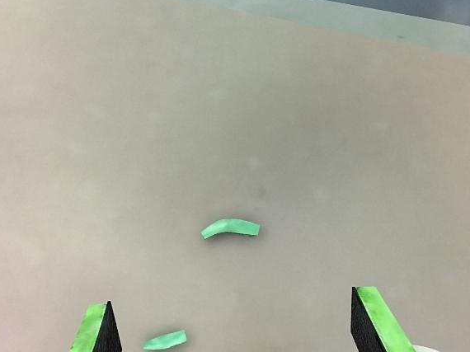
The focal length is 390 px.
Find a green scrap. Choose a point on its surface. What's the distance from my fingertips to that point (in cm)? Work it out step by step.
Where the fingertips would meet: pixel (232, 295), depth ≈ 15.3 cm
Green scrap: pixel (219, 225), depth ≈ 25.3 cm
Ahead = object depth - fingertip depth = 25.3 - 15.3 = 10.0 cm
Right of the fingertips ≈ -0.5 cm
Down from the fingertips ≈ -0.9 cm
Straight-line distance = √(ahead² + right² + down²) = √(10.0² + (-0.5)² + (-0.9)²) = 10.1 cm
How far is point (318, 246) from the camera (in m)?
0.248
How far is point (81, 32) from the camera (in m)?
0.355
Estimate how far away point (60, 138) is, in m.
0.299
